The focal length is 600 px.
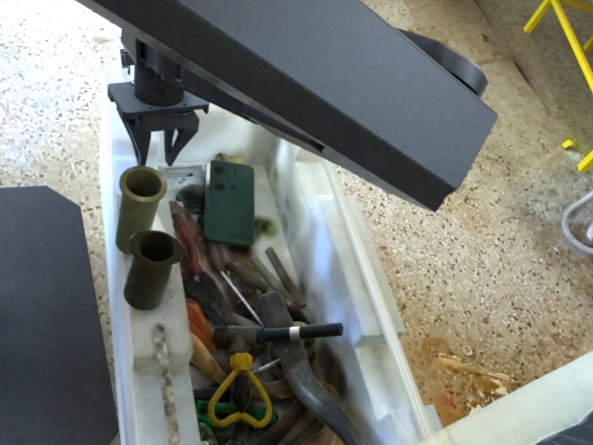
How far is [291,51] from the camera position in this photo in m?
0.352

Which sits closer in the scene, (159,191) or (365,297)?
(159,191)

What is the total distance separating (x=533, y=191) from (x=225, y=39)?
6.886 ft

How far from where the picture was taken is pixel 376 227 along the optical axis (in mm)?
1854

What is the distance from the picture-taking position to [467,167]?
17.44 inches

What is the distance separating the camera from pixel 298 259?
0.989 m

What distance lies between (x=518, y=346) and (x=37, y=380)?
1309mm

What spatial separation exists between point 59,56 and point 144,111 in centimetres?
138.0

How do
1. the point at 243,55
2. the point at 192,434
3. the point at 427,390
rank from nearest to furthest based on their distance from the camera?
the point at 243,55 → the point at 192,434 → the point at 427,390

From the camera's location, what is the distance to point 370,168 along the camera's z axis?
425mm

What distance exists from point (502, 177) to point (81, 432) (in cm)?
172.0

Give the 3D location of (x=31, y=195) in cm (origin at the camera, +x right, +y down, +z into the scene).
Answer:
(-55.0, -5.6, 124.3)

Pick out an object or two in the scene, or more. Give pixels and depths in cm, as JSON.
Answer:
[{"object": "dark gray wrench", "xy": [341, 421], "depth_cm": 75.6}, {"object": "dark bar", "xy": [310, 431], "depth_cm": 79.4}, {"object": "red handled pliers", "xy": [198, 290], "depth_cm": 90.0}, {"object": "green phone", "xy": [229, 213], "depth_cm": 98.5}, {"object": "long thin tube", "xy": [423, 424], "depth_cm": 72.9}, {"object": "olive sleeve", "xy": [138, 188], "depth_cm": 70.6}]

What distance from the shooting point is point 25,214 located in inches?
47.74

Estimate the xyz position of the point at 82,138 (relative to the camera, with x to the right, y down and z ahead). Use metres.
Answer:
(-0.604, -0.236, 1.687)

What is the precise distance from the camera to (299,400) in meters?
0.830

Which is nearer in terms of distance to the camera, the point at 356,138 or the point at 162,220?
the point at 356,138

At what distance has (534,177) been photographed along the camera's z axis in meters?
2.276
